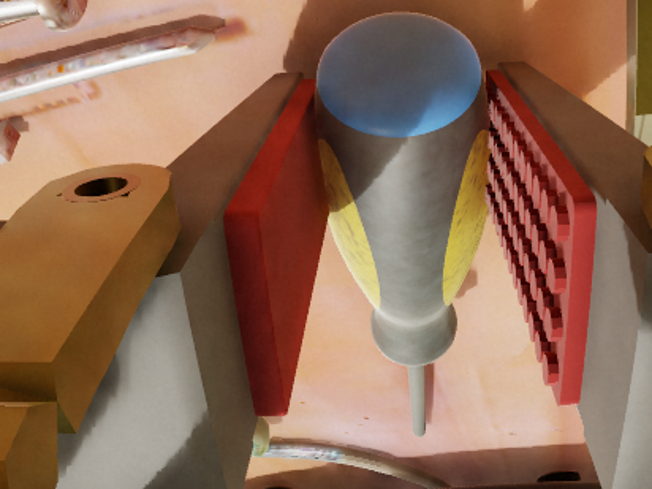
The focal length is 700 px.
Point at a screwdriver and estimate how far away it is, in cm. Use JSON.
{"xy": [407, 212], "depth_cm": 9.4}
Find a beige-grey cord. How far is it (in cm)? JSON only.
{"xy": [345, 458], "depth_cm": 26.5}
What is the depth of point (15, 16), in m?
0.09
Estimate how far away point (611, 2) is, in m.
0.10
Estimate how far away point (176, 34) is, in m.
0.10
